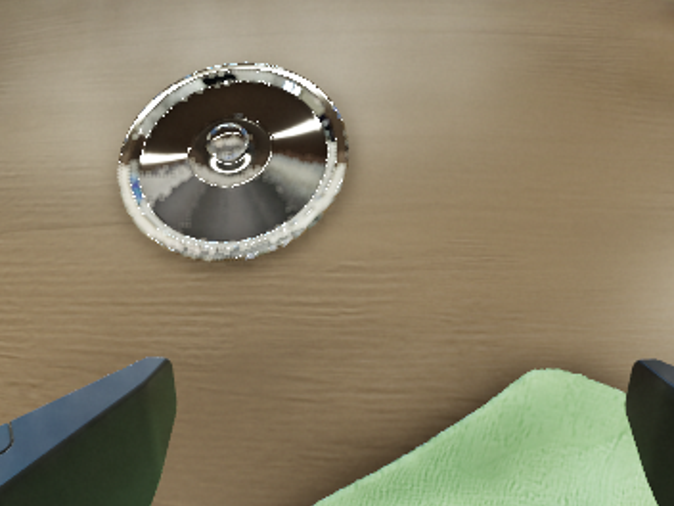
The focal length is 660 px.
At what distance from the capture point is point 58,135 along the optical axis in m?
0.28

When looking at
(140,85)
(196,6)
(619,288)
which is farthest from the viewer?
(196,6)

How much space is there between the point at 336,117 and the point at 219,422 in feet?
0.44

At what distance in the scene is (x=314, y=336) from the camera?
0.780ft

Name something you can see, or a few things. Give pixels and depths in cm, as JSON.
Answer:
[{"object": "metal pot lid", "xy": [228, 177], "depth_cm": 26.1}]

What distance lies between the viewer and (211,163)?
26.4 cm

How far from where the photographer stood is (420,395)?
0.745 feet

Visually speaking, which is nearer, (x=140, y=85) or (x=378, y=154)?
(x=378, y=154)

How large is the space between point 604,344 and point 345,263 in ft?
0.34

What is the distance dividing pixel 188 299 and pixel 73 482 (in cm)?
17.4

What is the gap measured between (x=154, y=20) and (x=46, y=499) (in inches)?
11.32

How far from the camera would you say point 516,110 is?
0.28 meters

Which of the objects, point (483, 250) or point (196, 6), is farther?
point (196, 6)

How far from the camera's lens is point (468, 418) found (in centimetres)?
21.0

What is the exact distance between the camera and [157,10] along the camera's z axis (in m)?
0.31

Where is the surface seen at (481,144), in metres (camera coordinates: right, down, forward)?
(0.061, -0.046, 0.271)

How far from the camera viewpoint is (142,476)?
0.302 feet

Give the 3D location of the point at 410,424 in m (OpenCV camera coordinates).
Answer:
(0.025, 0.060, 0.223)
